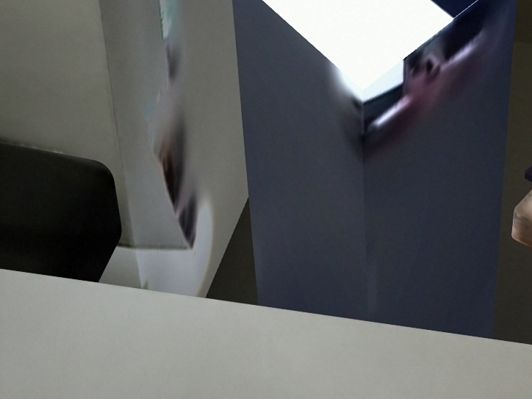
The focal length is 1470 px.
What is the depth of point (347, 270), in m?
1.452
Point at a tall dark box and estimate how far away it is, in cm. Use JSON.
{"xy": [337, 155], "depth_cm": 135.1}
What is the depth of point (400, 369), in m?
0.930
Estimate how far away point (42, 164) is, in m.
1.453
